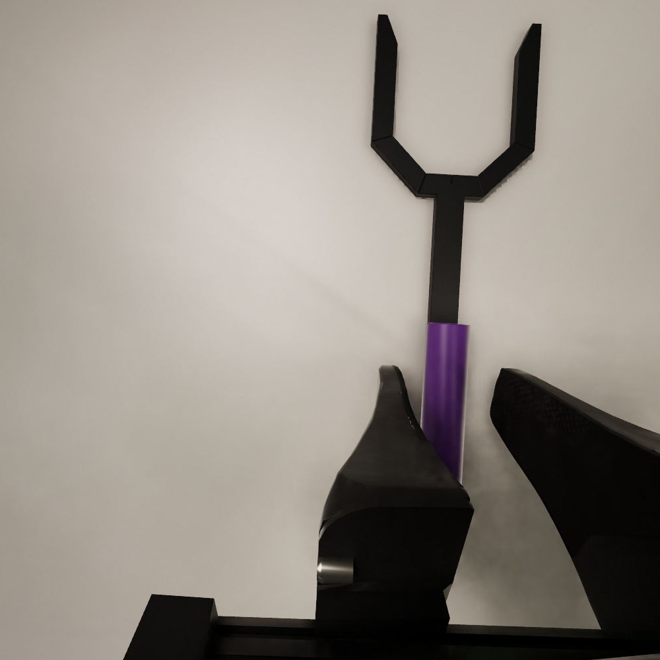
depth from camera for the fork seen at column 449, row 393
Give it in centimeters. Estimated at 12.1 cm.
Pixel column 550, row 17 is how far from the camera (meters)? 0.136 m or so.
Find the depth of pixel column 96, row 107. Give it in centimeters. Pixel column 96, row 107 sits about 13.4 cm away.
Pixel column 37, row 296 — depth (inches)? 5.3 in or so.
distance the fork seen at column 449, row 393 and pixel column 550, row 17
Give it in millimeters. Around 170 mm.
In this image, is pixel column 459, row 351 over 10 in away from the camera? no
